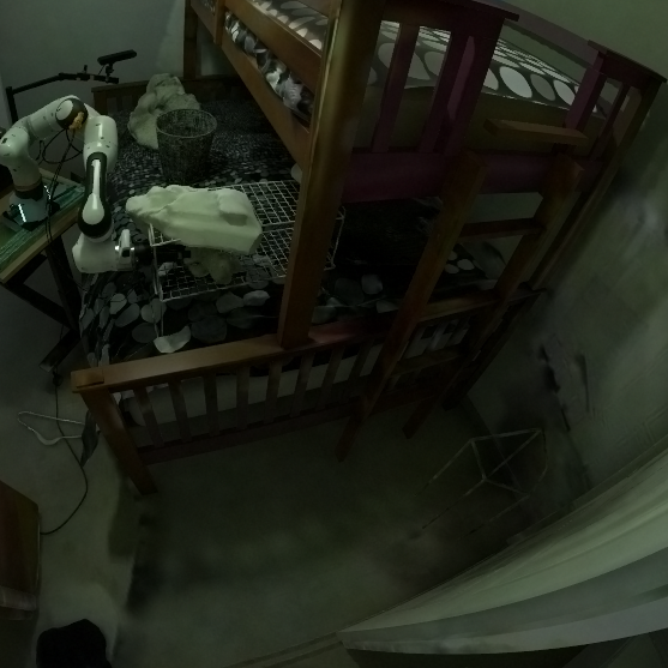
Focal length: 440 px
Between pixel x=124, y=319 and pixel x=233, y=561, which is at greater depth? pixel x=233, y=561
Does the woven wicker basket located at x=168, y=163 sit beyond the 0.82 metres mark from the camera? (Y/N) Y
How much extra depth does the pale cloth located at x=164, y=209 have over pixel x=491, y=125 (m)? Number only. 0.26
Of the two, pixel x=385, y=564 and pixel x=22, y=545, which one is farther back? pixel x=385, y=564
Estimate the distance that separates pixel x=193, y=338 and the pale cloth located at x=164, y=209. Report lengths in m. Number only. 0.41
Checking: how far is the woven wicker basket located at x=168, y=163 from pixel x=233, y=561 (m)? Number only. 1.70
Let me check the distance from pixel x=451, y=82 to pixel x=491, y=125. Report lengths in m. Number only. 0.12
